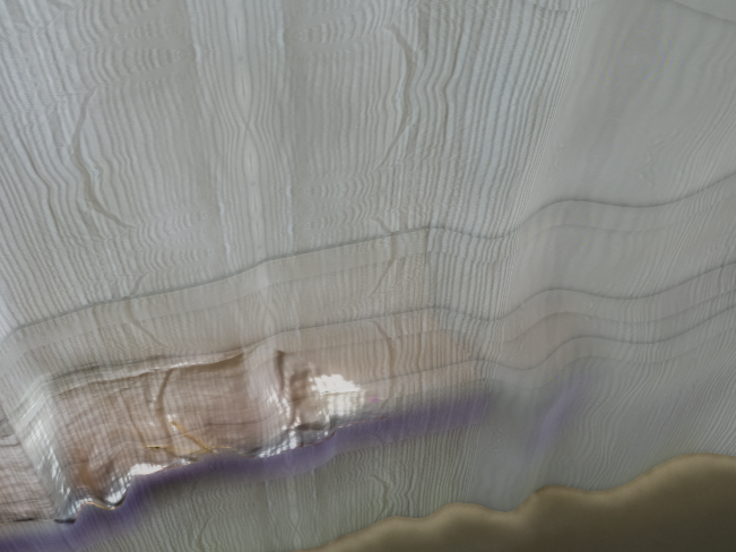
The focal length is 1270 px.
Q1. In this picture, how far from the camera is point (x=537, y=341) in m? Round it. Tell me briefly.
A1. Maybe 1.7 metres.

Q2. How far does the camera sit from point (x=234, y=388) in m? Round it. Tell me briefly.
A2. It's about 1.6 metres away.

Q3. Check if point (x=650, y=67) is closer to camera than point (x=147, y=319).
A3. yes

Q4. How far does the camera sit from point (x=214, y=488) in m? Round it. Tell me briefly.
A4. Close to 1.8 metres.

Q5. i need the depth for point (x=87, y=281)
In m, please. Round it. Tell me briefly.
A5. 1.3 metres from the camera.

